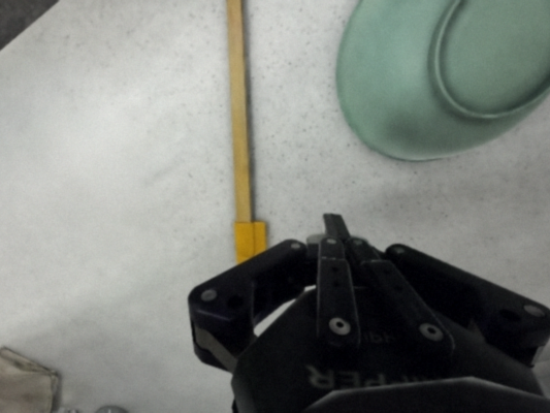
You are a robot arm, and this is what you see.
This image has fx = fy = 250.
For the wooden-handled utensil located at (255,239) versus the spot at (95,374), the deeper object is the spot at (95,374).
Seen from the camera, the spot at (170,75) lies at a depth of 241 mm.
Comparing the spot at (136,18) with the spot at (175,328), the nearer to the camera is the spot at (136,18).
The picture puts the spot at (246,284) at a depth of 94 mm.
